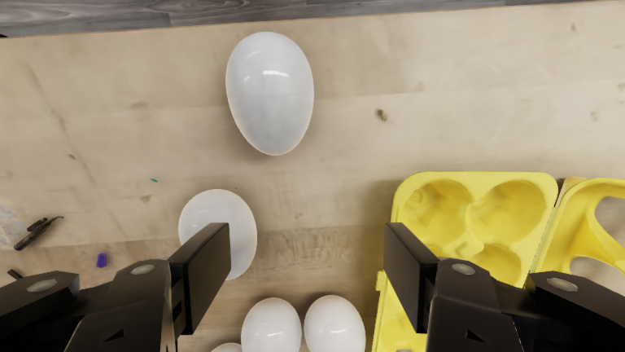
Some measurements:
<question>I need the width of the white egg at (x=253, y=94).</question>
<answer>~4.2cm</answer>
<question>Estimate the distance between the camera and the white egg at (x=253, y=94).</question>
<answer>~11.8cm</answer>
